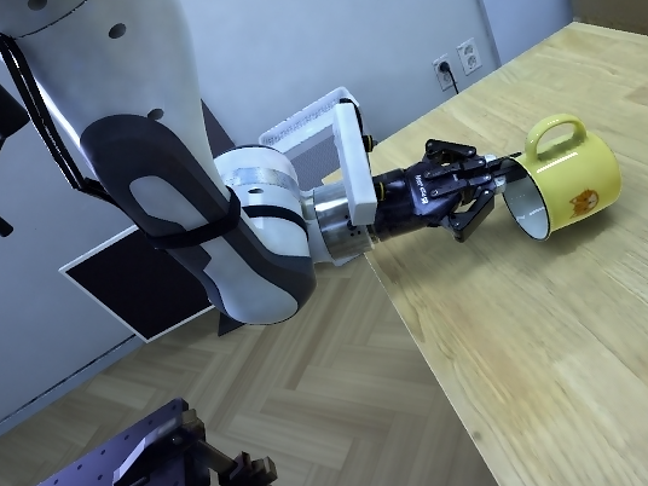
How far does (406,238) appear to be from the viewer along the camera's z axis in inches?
24.70

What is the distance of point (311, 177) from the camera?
1572mm

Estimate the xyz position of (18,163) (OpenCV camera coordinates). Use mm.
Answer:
(-1007, -260, 1618)

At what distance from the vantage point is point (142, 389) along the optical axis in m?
1.875

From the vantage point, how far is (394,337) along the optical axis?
1.431 meters

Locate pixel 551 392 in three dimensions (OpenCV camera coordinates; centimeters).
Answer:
(19.2, 12.6, 39.3)

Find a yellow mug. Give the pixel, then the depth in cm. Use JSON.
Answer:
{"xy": [571, 173], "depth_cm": 45.1}

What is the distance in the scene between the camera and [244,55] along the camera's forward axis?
164.3cm

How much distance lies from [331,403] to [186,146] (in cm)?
120.2

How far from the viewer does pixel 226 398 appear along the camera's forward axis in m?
1.606

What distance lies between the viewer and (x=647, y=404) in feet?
1.153

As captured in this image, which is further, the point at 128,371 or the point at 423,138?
the point at 128,371

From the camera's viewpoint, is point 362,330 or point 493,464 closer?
point 493,464

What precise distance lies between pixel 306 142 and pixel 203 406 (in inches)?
37.57

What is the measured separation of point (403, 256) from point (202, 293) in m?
1.252

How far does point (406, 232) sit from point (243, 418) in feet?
3.862

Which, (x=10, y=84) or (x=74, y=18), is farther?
(x=10, y=84)

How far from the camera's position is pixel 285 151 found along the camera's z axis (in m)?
1.510
